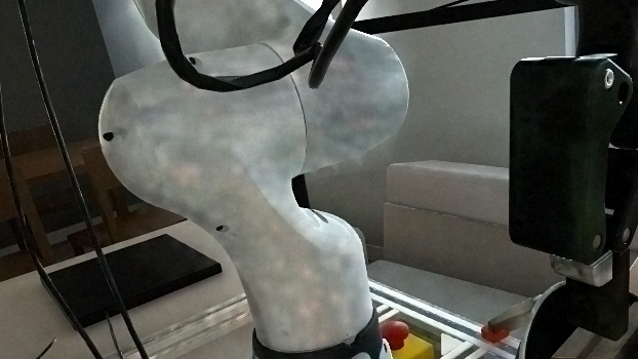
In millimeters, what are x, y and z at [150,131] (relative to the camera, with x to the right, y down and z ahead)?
(-107, -30, 375)

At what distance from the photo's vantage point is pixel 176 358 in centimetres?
85.2

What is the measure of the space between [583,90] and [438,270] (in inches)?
69.14

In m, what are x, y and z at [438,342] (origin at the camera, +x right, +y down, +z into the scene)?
(0.164, 0.224, 0.730)

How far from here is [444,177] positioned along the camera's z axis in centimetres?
178.8

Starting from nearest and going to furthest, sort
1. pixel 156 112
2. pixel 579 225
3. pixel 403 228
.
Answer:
pixel 579 225
pixel 156 112
pixel 403 228

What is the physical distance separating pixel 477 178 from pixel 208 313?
105.8cm

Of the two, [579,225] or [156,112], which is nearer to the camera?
[579,225]

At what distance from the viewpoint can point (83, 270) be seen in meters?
1.241

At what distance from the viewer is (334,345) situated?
46.2 centimetres

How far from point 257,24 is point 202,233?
3.329 ft

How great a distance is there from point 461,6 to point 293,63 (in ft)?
2.290

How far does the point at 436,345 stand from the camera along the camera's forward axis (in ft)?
2.405

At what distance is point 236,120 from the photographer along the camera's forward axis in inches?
15.46

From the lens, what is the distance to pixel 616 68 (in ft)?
0.472

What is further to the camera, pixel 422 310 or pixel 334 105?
pixel 422 310

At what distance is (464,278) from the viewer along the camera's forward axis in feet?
5.715
